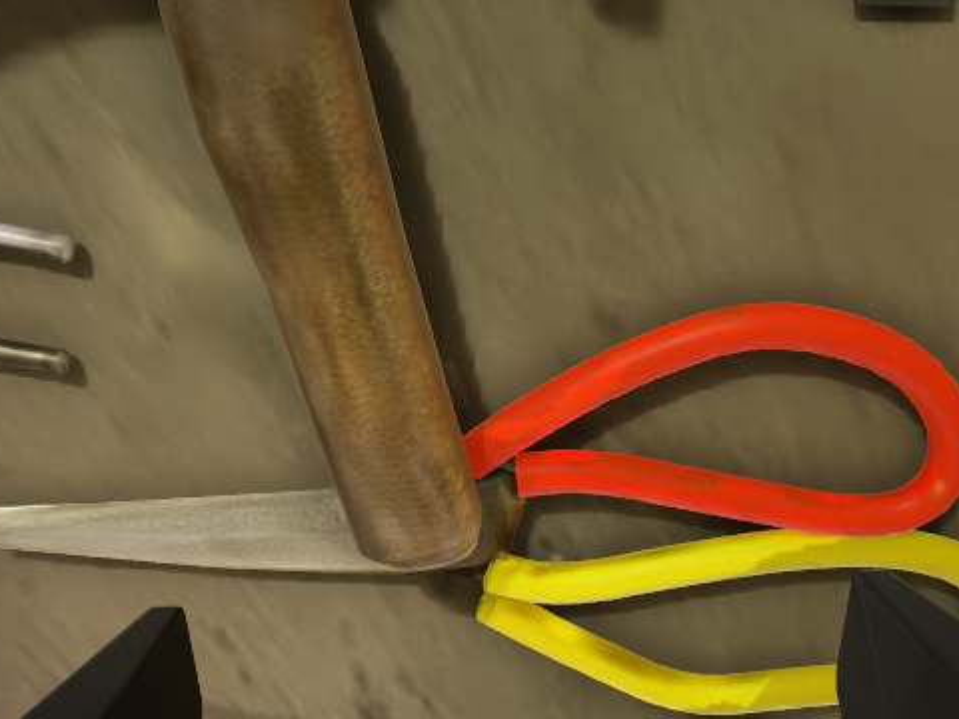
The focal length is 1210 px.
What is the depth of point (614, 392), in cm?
22.9
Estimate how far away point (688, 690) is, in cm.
27.1
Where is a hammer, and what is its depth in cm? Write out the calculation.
Location: (302, 206)
Opposite edges: (268, 293), (409, 251)
Size in pixels = sqrt((409 - 268)^2 + (293 - 251)^2) = 147 px
True size: about 2.4 cm
Depth = focal length * true size / size in pixels = 1210 * 2.4 / 147 = 19.8 cm
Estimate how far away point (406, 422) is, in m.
0.208
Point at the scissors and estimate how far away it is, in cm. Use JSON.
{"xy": [280, 536], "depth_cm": 24.9}
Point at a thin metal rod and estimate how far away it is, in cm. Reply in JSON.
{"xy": [32, 242], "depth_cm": 21.5}
